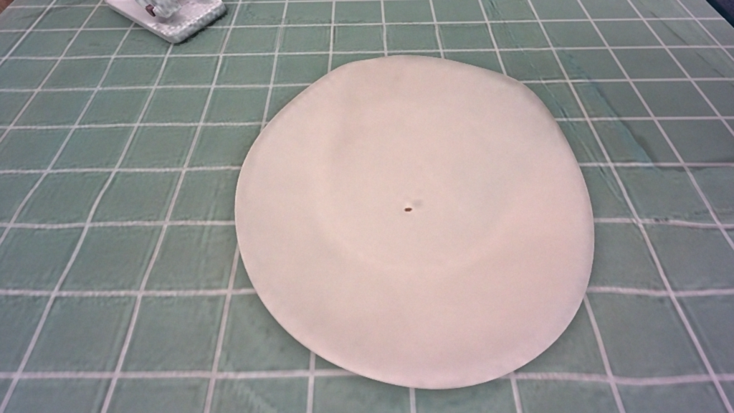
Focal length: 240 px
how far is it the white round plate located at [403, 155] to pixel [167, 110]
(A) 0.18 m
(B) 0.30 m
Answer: (A)
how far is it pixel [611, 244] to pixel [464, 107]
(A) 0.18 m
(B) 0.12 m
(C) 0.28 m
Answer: (B)
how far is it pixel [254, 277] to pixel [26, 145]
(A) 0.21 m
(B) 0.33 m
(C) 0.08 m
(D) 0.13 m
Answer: (A)
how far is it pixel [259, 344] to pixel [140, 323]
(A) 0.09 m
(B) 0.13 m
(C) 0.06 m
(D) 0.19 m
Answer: (C)
